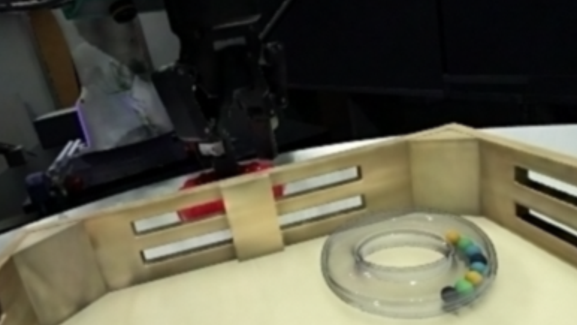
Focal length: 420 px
Question: Before I do anything, I need to know how wide the clear donut toy at pixel (x=347, y=244) is. Give it in cm.
Answer: around 7.8 cm

Question: The clear donut toy at pixel (x=347, y=244) is how far from the camera (cm)?
Answer: around 21.7 cm

